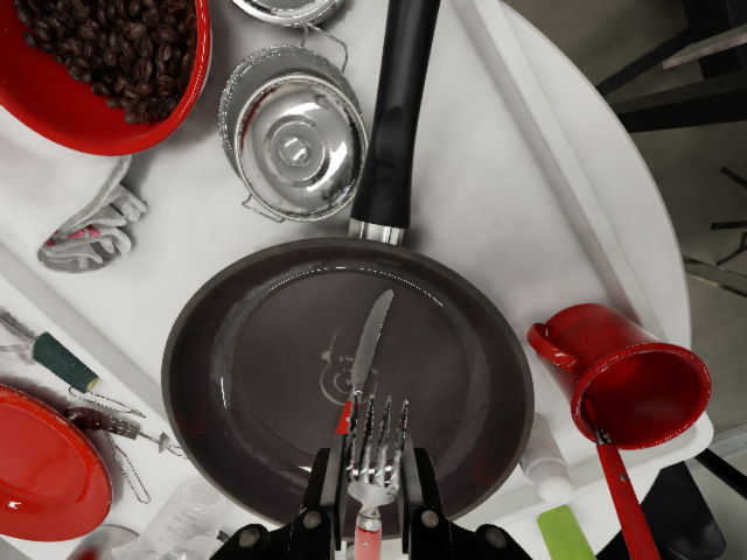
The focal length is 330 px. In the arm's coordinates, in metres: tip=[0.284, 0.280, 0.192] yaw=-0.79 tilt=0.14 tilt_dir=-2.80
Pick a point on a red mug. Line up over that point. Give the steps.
Red mug: at (655, 372)
Spot straight below the gripper: (382, 307)
Offset right in the image ≈ 0.222 m
Offset up in the image ≈ -0.038 m
Image right, in the arm's axes = (cos(yaw), sin(yaw)) = (cos(-0.79), sin(-0.79)) = (0.704, -0.710)
Image up, in the arm's axes = (-sin(yaw), cos(yaw)) = (0.710, 0.704)
Move = offset right × image right + offset up × image up = 0.222 × (0.704, -0.710) + (-0.038) × (0.710, 0.704) = (0.129, -0.184) m
Target = tip + move = (0.284, 0.280) + (0.129, -0.184) = (0.413, 0.096) m
Distance to move = √(0.129² + (-0.184)²) = 0.225 m
Lined up before moving (within 0.02 m)? 0.225 ≥ 0.02, so no
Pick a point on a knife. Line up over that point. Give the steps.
Knife: at (374, 330)
Spot straight below the gripper: (382, 307)
Offset right in the image ≈ -0.008 m
Offset up in the image ≈ -0.023 m
Image right, in the arm's axes = (cos(yaw), sin(yaw)) = (cos(-0.79), sin(-0.79)) = (0.704, -0.710)
Image up, in the arm's axes = (-sin(yaw), cos(yaw)) = (0.710, 0.704)
Move = offset right × image right + offset up × image up = -0.008 × (0.704, -0.710) + (-0.023) × (0.710, 0.704) = (-0.022, -0.011) m
Target = tip + move = (0.284, 0.280) + (-0.022, -0.011) = (0.262, 0.269) m
Distance to move = √((-0.022)² + (-0.011)²) = 0.025 m
Lined up before moving (within 0.02 m)? 0.025 ≥ 0.02, so no
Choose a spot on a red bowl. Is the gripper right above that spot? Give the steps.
Red bowl: at (56, 103)
Spot straight below the gripper: (382, 307)
Offset right in the image ≈ -0.229 m
Offset up in the image ≈ 0.161 m
Image right, in the arm's axes = (cos(yaw), sin(yaw)) = (cos(-0.79), sin(-0.79)) = (0.704, -0.710)
Image up, in the arm's axes = (-sin(yaw), cos(yaw)) = (0.710, 0.704)
Move = offset right × image right + offset up × image up = -0.229 × (0.704, -0.710) + 0.161 × (0.710, 0.704) = (-0.047, 0.276) m
Target = tip + move = (0.284, 0.280) + (-0.047, 0.276) = (0.237, 0.556) m
Distance to move = √((-0.047)² + 0.276²) = 0.280 m
Lined up (within 0.02 m)? 0.280 ≥ 0.02, so no
